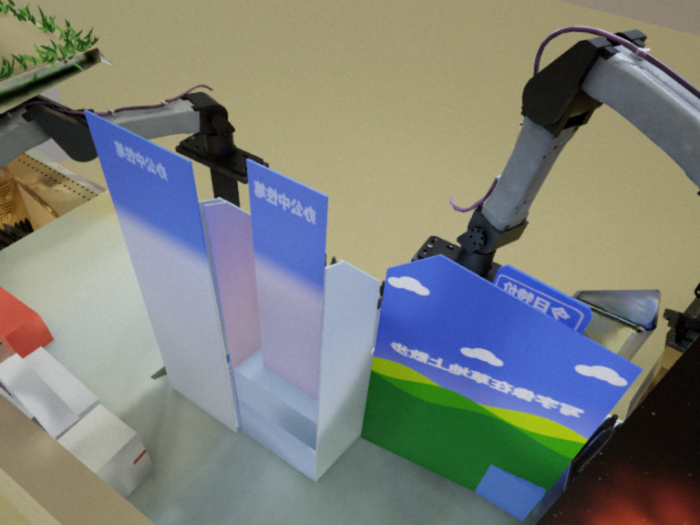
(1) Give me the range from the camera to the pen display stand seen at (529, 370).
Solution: Approximately 48.6 centimeters.
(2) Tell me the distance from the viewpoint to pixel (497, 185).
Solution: Approximately 80.5 centimeters.
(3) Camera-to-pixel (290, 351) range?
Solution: Approximately 55.0 centimeters.
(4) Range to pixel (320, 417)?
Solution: Approximately 55.2 centimeters.
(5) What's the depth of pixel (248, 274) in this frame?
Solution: Approximately 52.9 centimeters.
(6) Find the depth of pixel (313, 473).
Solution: Approximately 65.3 centimeters.
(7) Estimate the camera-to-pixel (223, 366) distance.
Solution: Approximately 59.6 centimeters.
